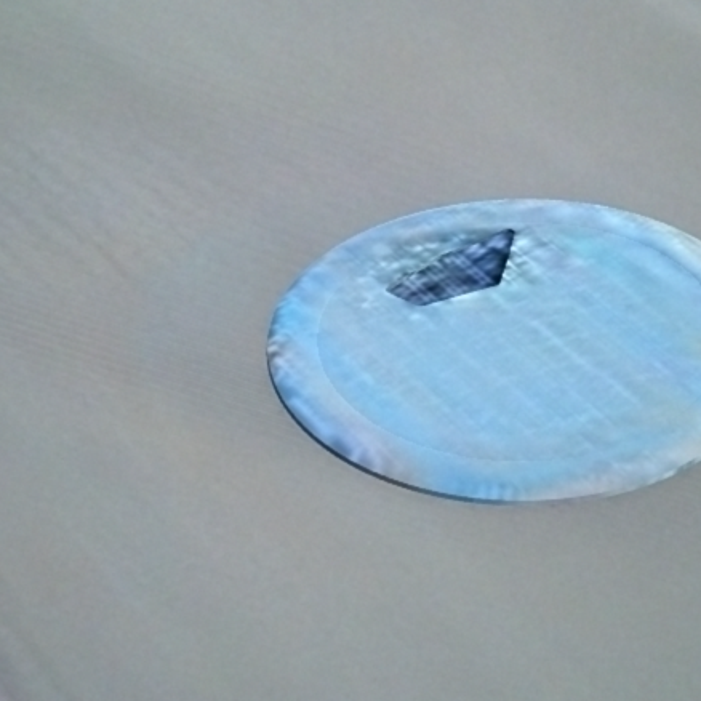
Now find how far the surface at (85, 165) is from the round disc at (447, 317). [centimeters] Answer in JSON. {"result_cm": 7.7}
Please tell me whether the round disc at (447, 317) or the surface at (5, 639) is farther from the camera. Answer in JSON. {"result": "round disc at (447, 317)"}
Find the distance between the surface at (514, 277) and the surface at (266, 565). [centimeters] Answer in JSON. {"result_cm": 7.3}
